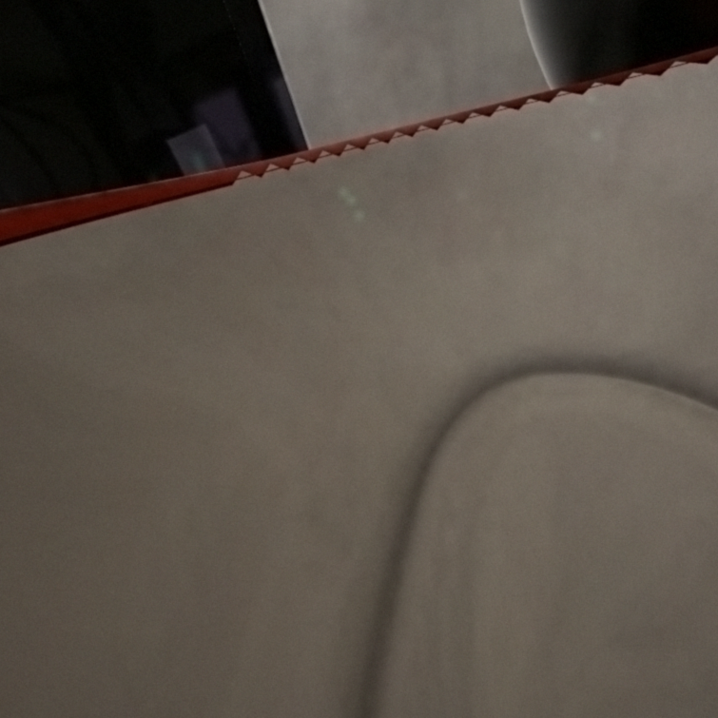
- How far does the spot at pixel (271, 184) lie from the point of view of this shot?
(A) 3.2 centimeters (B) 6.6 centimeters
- B
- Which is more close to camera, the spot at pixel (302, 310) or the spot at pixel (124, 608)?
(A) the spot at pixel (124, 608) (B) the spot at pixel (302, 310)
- A
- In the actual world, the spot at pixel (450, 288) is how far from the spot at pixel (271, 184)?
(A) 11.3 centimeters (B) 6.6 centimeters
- B
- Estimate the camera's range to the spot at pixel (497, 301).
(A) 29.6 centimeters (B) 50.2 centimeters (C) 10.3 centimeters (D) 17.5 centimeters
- C
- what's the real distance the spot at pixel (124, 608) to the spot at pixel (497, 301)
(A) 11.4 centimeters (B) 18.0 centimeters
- A
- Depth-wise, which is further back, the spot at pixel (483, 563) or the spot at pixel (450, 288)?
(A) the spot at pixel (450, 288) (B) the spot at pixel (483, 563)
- A
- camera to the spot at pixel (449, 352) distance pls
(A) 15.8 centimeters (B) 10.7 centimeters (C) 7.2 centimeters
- B
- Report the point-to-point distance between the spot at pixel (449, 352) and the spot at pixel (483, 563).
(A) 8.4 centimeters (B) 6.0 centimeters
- B
